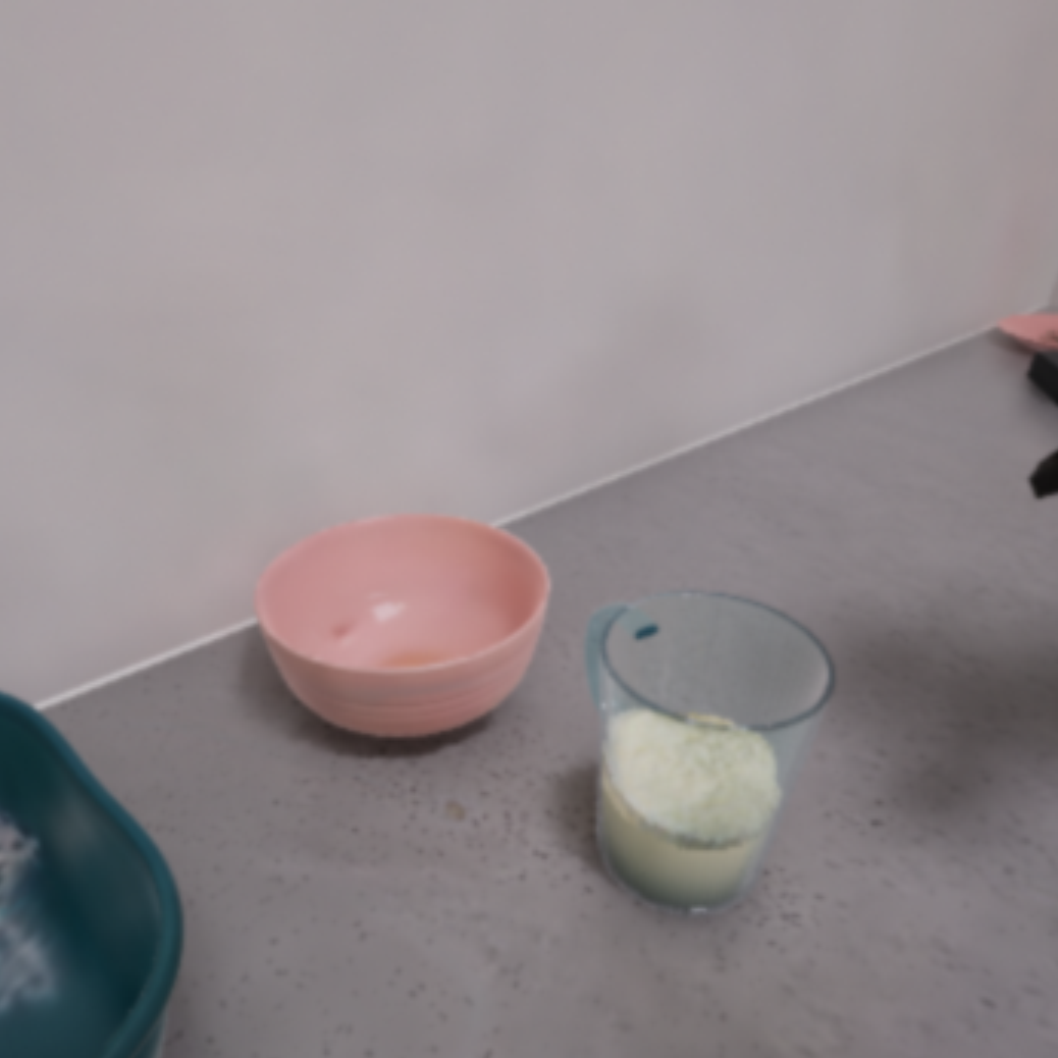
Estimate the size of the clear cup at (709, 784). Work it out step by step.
Actual span ≈ 12.8 cm
Edge pixels: (709, 593), (709, 917)
Apparent span = 917 − 593 = 324 px
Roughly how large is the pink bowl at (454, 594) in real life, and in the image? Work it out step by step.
Actual span ≈ 13.1 cm
Edge pixels: (259, 625), (540, 625)
Apparent span = 540 − 259 = 281 px
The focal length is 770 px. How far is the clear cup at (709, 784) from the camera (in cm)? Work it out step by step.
Depth = focal length × actual span ÷ apparent span = 770 × 12.8 ÷ 324 = 30.4 cm
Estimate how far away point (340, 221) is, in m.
0.417
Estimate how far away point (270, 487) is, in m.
0.456
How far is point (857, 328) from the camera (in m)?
0.847
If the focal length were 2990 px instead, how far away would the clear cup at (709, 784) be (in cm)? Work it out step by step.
Depth = focal length × actual span ÷ apparent span = 2990 × 12.8 ÷ 324 = 118.1 cm
